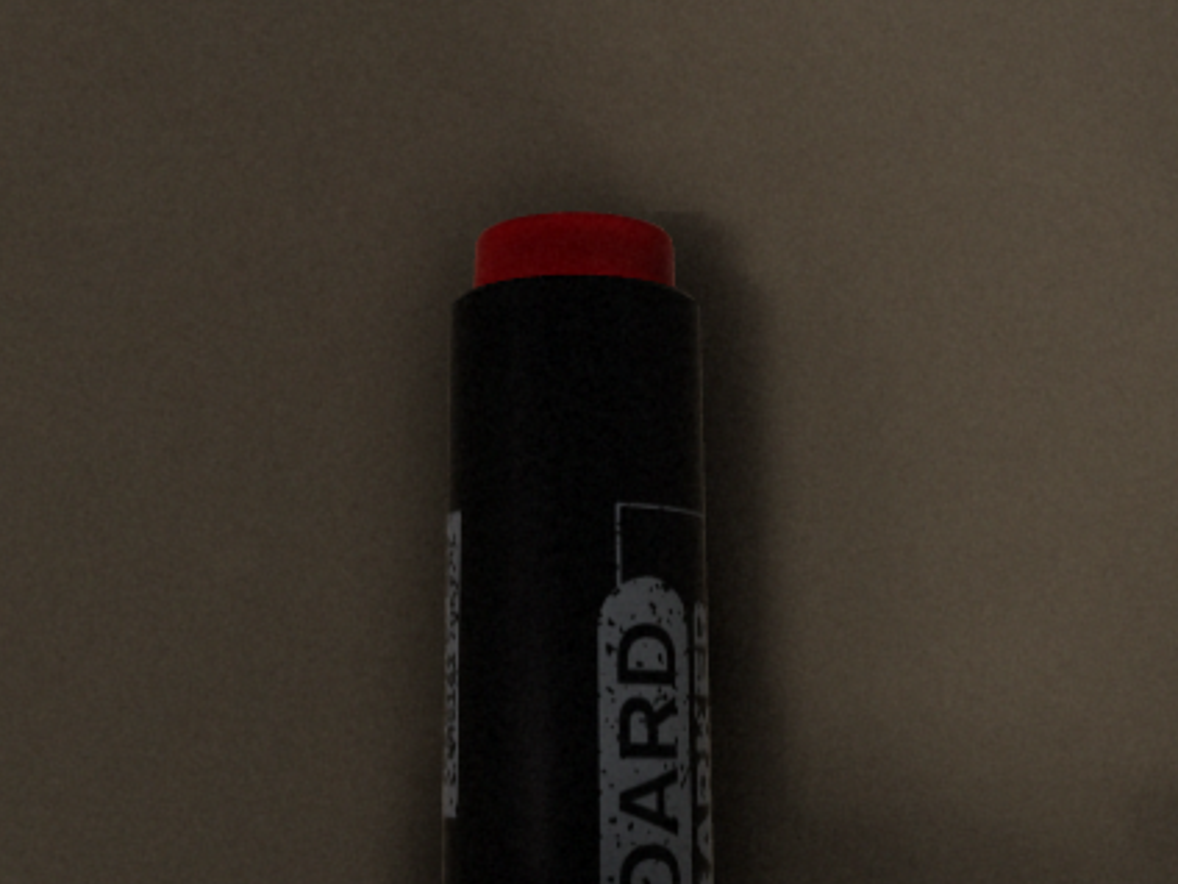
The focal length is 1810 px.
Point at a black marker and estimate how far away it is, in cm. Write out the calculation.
Location: (545, 476)
Edge pixels: (444, 607), (708, 607)
Size in pixels = 708 - 444 = 264 px
Actual size ≈ 1.8 cm
Depth = focal length * actual size / size in pixels = 1810 * 1.8 / 264 = 12.3 cm
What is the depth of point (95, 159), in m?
0.149
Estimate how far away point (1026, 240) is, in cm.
14.4
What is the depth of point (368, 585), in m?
0.138
